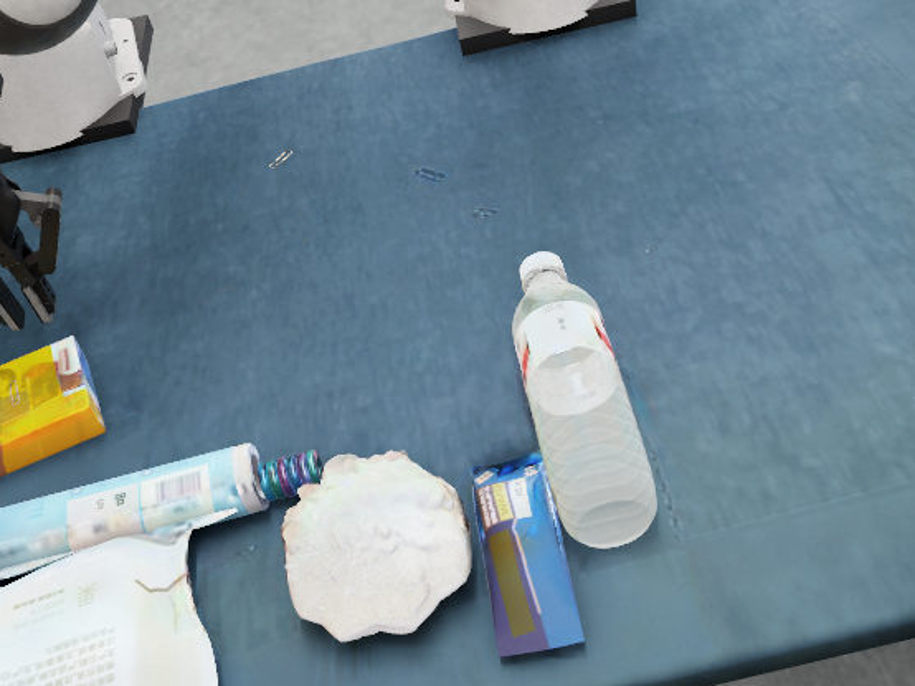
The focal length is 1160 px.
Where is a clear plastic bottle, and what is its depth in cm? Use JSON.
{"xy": [613, 473], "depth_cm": 67.6}
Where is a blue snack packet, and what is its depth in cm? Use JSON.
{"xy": [507, 546], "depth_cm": 70.3}
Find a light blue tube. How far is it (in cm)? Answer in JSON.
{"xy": [197, 490], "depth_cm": 75.4}
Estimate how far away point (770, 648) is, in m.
0.654
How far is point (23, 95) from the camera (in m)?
1.093
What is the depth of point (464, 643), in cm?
69.0
